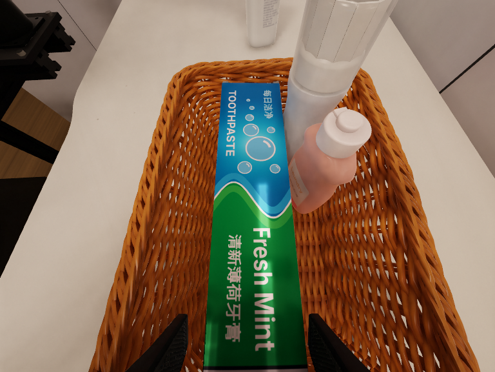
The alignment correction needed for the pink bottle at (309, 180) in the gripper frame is 47 millimetres to the right and 89 millimetres up.
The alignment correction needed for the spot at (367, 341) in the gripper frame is 86 millimetres to the right and 27 millimetres down.
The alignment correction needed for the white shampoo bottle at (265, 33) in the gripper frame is 33 millimetres to the right and 347 millimetres up.
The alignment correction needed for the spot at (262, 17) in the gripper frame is 24 millimetres to the right and 354 millimetres up.
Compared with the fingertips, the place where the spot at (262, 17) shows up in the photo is higher.
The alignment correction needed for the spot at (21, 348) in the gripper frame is 213 millimetres to the left and 69 millimetres down.
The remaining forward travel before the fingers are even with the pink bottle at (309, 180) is 33 millimetres.
